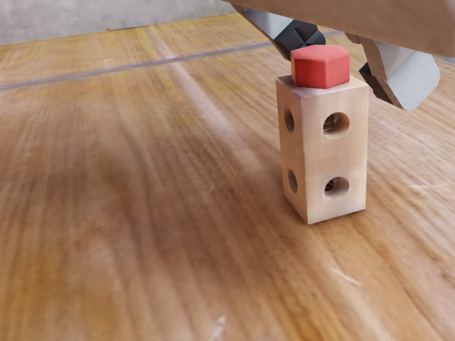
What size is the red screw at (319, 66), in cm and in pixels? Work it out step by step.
Physical span ≈ 2.4 cm
Opposite edges: (291, 66), (349, 66)
Apparent span = 349 - 291 = 58 px
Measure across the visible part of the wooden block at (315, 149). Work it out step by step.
Physical span ≈ 4.0 cm
Opposite edges: (280, 149), (367, 149)
Apparent span = 367 - 280 = 87 px
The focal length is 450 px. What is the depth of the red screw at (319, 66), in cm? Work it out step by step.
Distance from the camera = focal length × physical span / apparent span = 450 × 2.4 / 58 = 18.6 cm
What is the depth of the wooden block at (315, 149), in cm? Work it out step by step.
Distance from the camera = focal length × physical span / apparent span = 450 × 4.0 / 87 = 20.7 cm
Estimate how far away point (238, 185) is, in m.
0.238
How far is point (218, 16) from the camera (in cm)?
68.5
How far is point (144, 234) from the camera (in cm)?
20.5
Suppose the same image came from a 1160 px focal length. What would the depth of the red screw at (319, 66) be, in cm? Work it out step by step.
Distance from the camera = focal length × physical span / apparent span = 1160 × 2.4 / 58 = 48.0 cm
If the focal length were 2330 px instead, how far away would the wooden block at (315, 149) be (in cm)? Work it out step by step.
Distance from the camera = focal length × physical span / apparent span = 2330 × 4.0 / 87 = 107.1 cm
